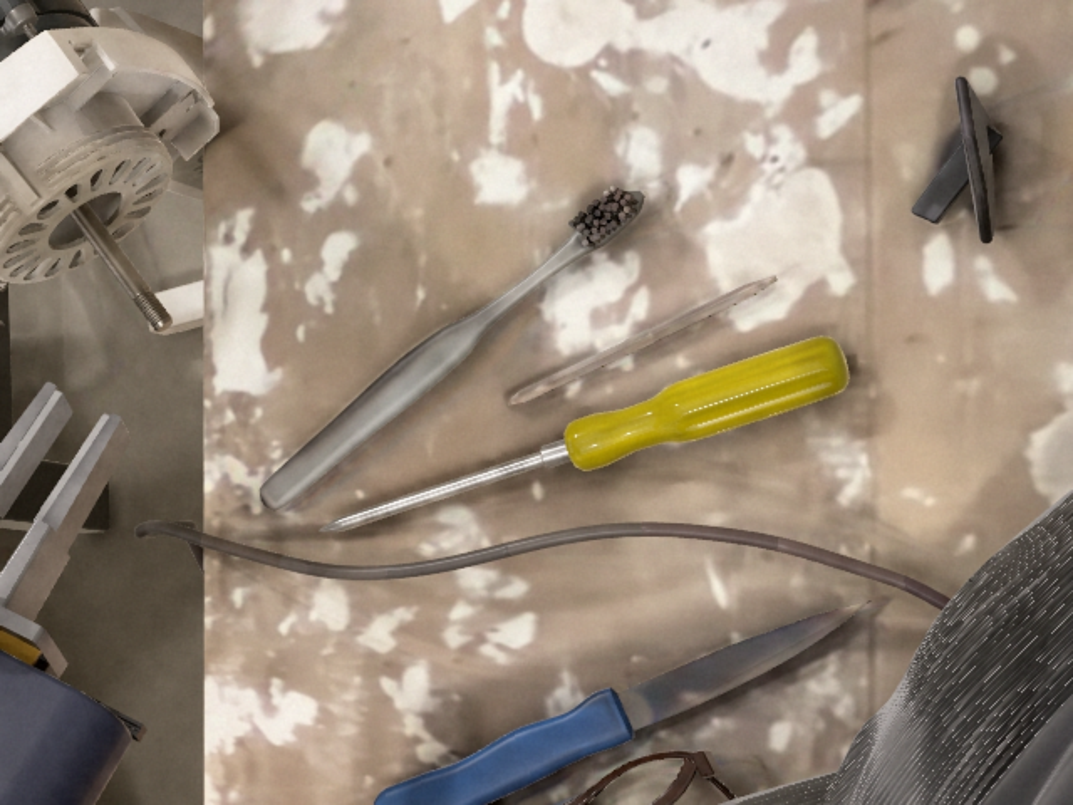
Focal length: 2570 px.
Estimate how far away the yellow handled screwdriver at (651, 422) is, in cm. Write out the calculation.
Real size ≈ 21.9 cm
Endpoints: (328, 531), (845, 358)
Apparent size = sqrt((845 - 328)^2 + (531 - 358)^2) = 545 px
Depth = focal length * real size / apparent size = 2570 * 21.9 / 545 = 103.3 cm
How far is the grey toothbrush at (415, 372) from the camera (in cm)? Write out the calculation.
Real size ≈ 19.9 cm
Endpoints: (261, 499), (637, 191)
Apparent size = sqrt((637 - 261)^2 + (499 - 191)^2) = 486 px
Depth = focal length * real size / apparent size = 2570 * 19.9 / 486 = 105.2 cm
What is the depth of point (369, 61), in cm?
105.1
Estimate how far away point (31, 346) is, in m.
1.983
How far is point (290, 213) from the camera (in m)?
1.057
